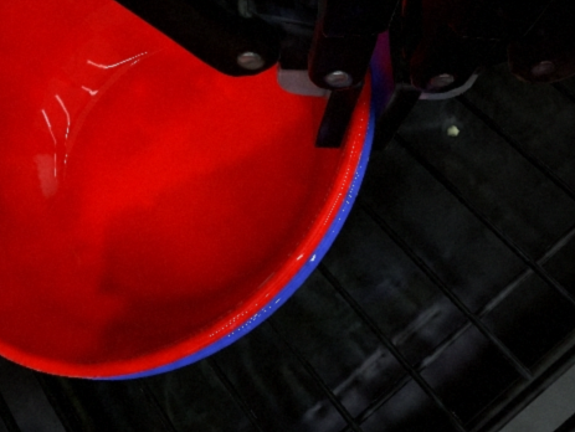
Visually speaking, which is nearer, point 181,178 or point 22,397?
point 181,178

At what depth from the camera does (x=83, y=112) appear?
0.22 metres

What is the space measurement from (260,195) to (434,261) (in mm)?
84

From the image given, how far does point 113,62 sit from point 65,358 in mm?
115

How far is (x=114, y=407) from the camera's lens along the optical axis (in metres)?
0.26

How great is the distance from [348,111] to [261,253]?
6.1 cm

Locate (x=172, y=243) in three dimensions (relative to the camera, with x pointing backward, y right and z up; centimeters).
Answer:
(-19.7, -3.7, -0.9)

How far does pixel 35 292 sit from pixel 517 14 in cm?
15.4

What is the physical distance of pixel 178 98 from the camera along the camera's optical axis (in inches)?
8.31

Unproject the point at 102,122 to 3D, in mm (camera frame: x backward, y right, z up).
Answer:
(-219, -67, 34)

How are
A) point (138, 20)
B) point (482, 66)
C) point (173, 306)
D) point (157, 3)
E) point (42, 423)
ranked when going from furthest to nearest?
point (42, 423) → point (138, 20) → point (173, 306) → point (482, 66) → point (157, 3)

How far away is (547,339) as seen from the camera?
0.21m

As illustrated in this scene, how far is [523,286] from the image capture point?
0.23m

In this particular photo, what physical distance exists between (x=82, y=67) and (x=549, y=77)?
0.16 meters

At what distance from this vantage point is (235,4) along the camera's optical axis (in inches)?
4.29

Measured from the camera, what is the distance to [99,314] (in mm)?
185

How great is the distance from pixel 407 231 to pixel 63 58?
145 mm

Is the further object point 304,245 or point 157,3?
point 304,245

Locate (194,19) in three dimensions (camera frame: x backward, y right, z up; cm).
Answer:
(-10.1, -1.6, 3.3)

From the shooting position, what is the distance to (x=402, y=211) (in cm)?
24.9

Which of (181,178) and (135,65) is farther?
(135,65)

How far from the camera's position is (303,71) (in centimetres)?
13.1

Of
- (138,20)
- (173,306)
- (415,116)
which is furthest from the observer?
(415,116)
